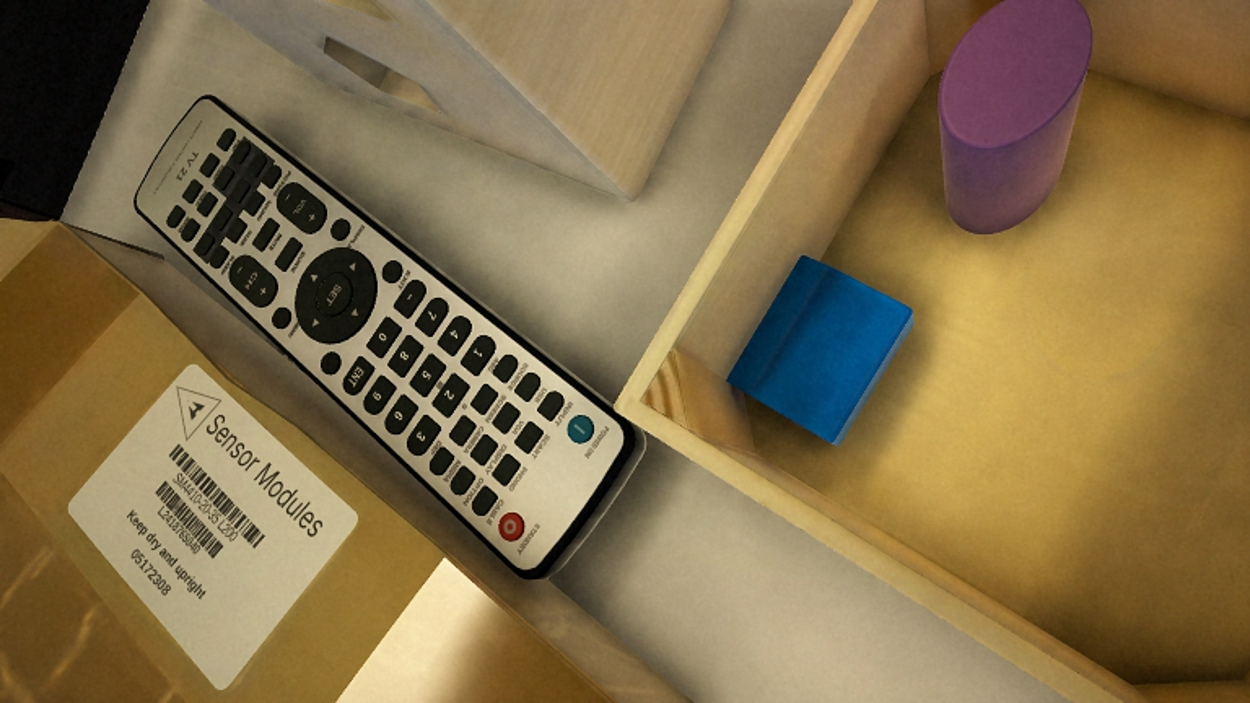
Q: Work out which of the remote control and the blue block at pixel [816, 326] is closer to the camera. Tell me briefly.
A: The closer one is the blue block.
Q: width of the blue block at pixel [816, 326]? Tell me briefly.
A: Around 0.031 m, I'd say.
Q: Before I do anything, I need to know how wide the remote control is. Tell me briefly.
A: Something like 0.050 m.
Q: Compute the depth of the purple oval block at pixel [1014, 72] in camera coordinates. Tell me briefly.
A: About 0.165 m.
